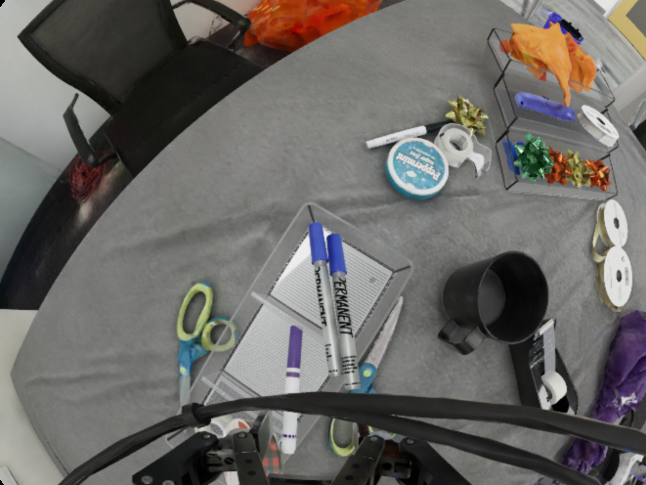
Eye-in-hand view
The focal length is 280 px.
Operator: Relative to the black cup at pixel (492, 302), how far back does the chair at pixel (129, 42) sit? Measure in centimeters.
Robot: Depth difference is 32.8 cm.
Operator: what is distance of the round teal tin at pixel (415, 164) to the camera
Measure in centimeters.
Robot: Roughly 31.6 cm from the viewpoint.
Operator: I need to know: is the red bow at pixel (601, 171) over 58 cm from the camera?
Robot: No.
